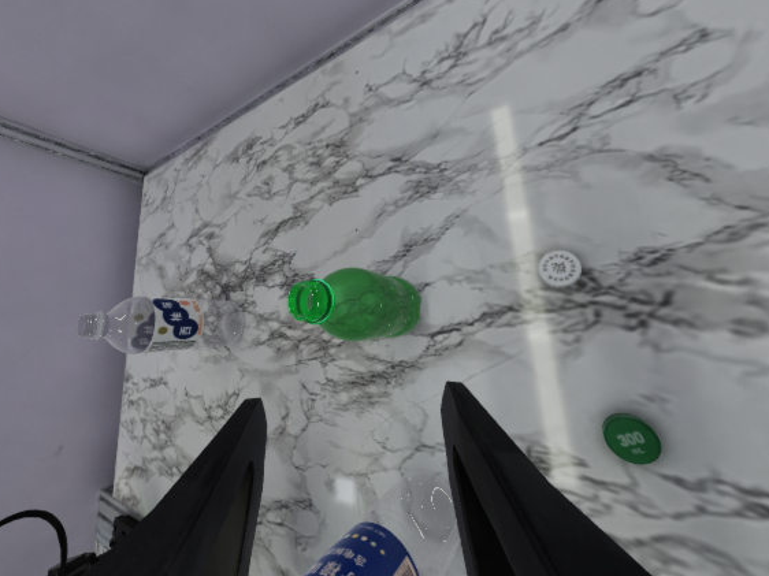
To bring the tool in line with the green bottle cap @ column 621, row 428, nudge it right.
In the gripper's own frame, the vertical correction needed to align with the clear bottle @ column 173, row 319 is 7.0 inches down.
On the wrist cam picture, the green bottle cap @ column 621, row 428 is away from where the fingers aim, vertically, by 5.1 inches down.
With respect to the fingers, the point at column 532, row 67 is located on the right.
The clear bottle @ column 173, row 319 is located 14.7 inches from the end effector's fingertips.
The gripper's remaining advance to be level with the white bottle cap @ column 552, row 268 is 6.4 inches.
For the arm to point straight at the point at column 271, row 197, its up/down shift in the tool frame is 2.9 inches down.
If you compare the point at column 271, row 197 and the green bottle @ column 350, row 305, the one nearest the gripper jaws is the green bottle @ column 350, row 305.
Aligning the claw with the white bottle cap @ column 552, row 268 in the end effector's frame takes 6.9 inches to the right and 2.0 inches down.
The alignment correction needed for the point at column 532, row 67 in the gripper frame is 7.4 inches to the right and 3.7 inches up.
